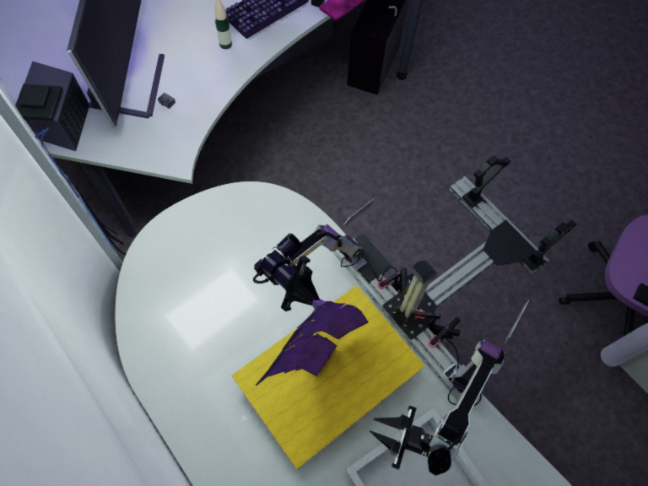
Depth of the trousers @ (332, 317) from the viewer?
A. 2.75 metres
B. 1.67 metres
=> B. 1.67 metres
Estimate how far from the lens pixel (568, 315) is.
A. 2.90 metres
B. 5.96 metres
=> A. 2.90 metres
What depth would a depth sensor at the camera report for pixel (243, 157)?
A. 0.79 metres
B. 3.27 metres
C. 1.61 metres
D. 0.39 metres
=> B. 3.27 metres
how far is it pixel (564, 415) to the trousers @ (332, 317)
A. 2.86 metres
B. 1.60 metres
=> B. 1.60 metres
